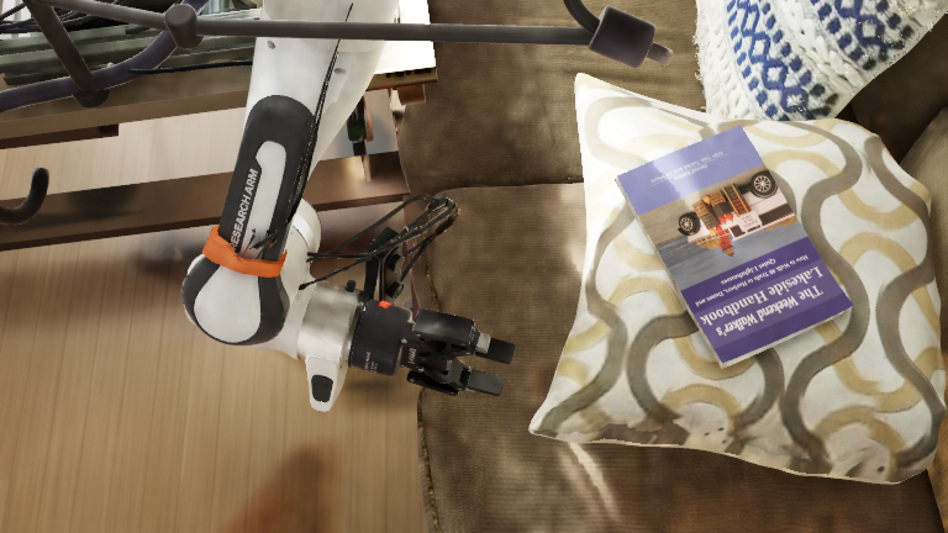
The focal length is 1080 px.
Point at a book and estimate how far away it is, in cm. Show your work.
Position in the image: (769, 265)
Edges: (677, 150), (788, 339)
Apparent span = sqrt((788 - 677)^2 + (339 - 150)^2) = 219 px
Physical span ≈ 23.5 cm
Distance from the camera = focal length * physical span / apparent span = 1080 * 23.5 / 219 = 115.9 cm
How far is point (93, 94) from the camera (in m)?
1.214
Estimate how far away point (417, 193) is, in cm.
153.6
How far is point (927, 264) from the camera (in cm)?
118.5
